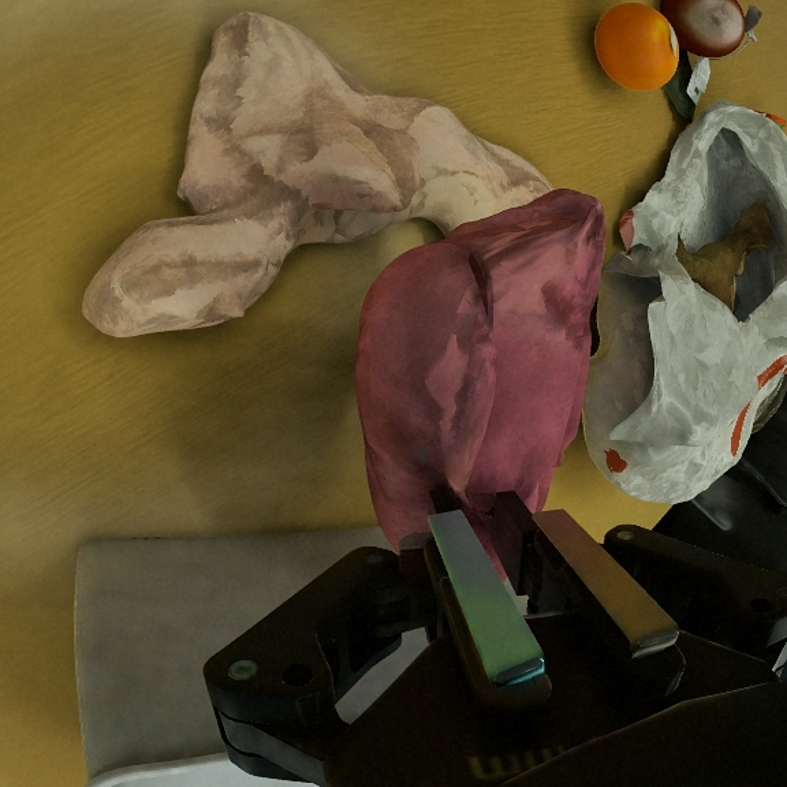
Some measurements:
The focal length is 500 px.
the orange fruit seen at (619, 45) approach depth from the jaw tips: 14.4 centimetres
the white plastic bag seen at (653, 426) approach depth from the jaw tips: 16.2 centimetres
the pale pink cloth seen at (316, 125) approach depth from the jaw tips: 4.6 centimetres
required lateral move for the pale pink cloth seen at (316, 125): left
end effector centering move for the orange fruit seen at (619, 45): 14.3 centimetres right, then 26.8 centimetres up
